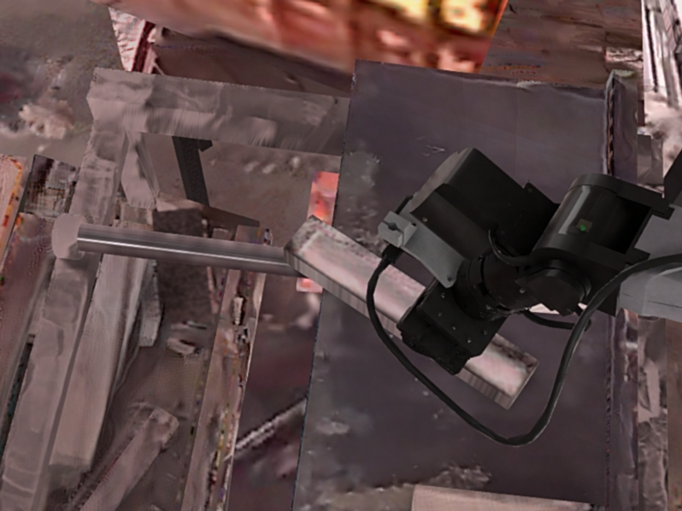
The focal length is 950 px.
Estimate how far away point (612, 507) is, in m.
0.857
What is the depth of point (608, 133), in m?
1.024
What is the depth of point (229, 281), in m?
1.233
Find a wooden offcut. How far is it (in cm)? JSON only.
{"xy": [335, 257], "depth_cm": 91.2}
